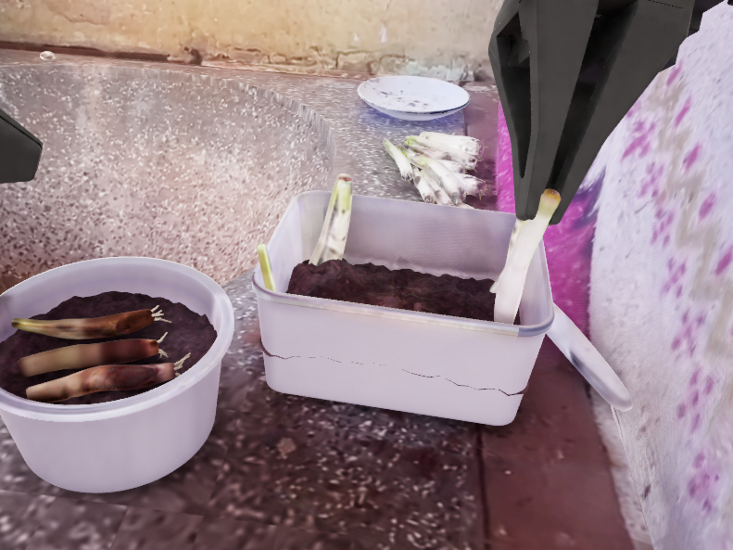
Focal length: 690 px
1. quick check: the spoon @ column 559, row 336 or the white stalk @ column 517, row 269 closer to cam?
the white stalk
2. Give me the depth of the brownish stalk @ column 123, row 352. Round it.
27 centimeters
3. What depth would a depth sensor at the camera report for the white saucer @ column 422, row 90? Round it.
70 centimeters
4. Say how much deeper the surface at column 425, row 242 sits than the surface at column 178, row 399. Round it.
12 centimeters
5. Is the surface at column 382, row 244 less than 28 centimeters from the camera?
no
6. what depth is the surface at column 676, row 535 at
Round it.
28 centimeters
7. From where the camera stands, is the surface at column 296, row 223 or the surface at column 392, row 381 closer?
the surface at column 392, row 381
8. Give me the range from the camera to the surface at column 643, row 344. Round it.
34 centimeters
